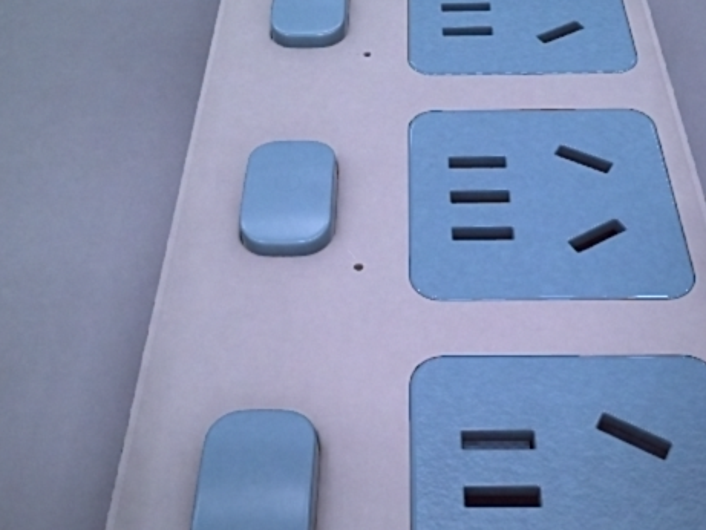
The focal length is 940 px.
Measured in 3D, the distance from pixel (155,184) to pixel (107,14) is 0.054m.
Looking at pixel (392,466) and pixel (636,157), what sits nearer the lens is pixel (392,466).
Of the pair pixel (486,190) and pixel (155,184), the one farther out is pixel (155,184).
